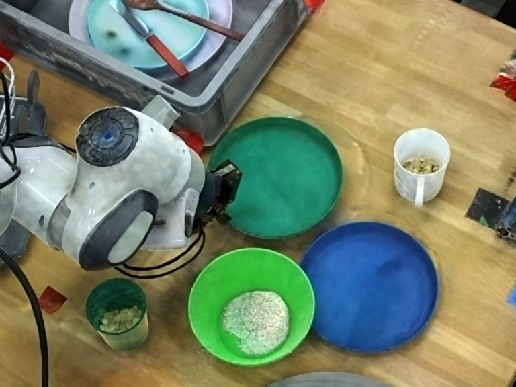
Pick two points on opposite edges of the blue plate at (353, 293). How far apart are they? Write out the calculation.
Real size ~ 17.9 cm
Opposite edges: (358, 221), (384, 351)
Size in pixels = sqrt((384 - 358)**2 + (351 - 221)**2) = 133 px
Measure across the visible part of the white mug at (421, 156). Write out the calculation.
Real size ~ 10.5 cm
Opposite edges: (421, 128), (421, 205)
Size in pixels = 205 - 128 = 77 px
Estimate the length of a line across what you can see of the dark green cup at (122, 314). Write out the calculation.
Real size ~ 7.3 cm
Opposite edges: (87, 317), (146, 312)
Size in pixels = sqrt((146 - 87)**2 + (317 - 312)**2) = 59 px
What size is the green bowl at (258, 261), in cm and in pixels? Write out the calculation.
Real size ~ 15.8 cm
Opposite edges: (188, 307), (315, 307)
Size in pixels = 315 - 188 = 127 px
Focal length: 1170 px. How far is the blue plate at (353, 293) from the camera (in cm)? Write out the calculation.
Distance from the camera = focal length * real size / size in pixels = 1170 * 17.9 / 133 = 157.5 cm
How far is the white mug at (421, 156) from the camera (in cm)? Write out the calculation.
Distance from the camera = focal length * real size / size in pixels = 1170 * 10.5 / 77 = 159.5 cm
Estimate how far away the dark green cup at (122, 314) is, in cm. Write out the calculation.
Distance from the camera = focal length * real size / size in pixels = 1170 * 7.3 / 59 = 144.8 cm
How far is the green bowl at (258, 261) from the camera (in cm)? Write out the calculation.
Distance from the camera = focal length * real size / size in pixels = 1170 * 15.8 / 127 = 145.6 cm
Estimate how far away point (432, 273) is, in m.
1.516
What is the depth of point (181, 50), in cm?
171.5
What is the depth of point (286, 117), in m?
1.605
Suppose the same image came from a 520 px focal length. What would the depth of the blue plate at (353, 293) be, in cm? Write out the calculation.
Distance from the camera = focal length * real size / size in pixels = 520 * 17.9 / 133 = 70.0 cm
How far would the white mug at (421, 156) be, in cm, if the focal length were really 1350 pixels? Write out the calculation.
Distance from the camera = focal length * real size / size in pixels = 1350 * 10.5 / 77 = 184.1 cm
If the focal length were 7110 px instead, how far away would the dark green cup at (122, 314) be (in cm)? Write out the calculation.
Distance from the camera = focal length * real size / size in pixels = 7110 * 7.3 / 59 = 879.7 cm
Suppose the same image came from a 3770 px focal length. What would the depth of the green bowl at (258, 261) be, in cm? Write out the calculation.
Distance from the camera = focal length * real size / size in pixels = 3770 * 15.8 / 127 = 469.0 cm
